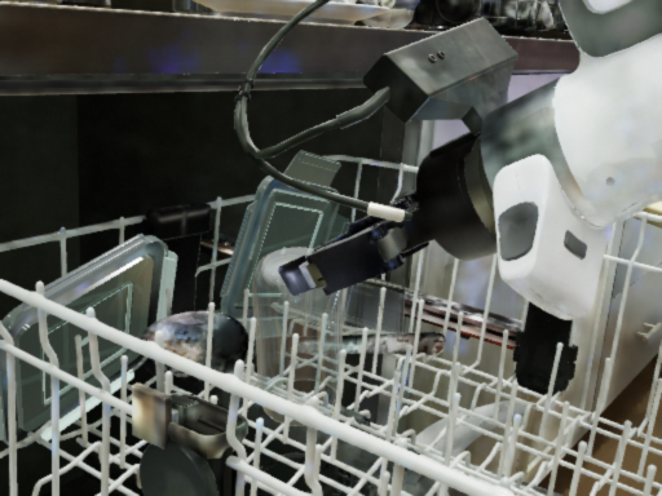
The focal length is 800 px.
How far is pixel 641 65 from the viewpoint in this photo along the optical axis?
39.5 centimetres

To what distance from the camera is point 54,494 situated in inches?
17.32

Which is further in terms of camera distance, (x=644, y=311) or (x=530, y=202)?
(x=644, y=311)

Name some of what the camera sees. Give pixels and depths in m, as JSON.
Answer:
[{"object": "dishwasher rack", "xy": [176, 451], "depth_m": 0.346}]

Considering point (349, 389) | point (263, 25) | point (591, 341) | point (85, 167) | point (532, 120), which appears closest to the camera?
point (532, 120)

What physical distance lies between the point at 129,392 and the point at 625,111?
3.322 ft

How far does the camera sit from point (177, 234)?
68.7cm

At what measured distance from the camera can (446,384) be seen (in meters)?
1.067

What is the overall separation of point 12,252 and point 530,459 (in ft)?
3.131

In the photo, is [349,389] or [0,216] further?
[0,216]

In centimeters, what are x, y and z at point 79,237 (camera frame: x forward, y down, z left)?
(125.0, -1.7, 39.4)

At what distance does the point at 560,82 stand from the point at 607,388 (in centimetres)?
40.4

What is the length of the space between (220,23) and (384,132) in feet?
1.138

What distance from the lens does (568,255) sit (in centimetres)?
42.9

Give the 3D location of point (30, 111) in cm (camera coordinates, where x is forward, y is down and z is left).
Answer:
(113.1, -19.3, 42.6)

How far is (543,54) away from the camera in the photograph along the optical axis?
1.050 metres

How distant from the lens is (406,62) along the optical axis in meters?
0.427

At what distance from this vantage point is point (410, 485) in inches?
23.20
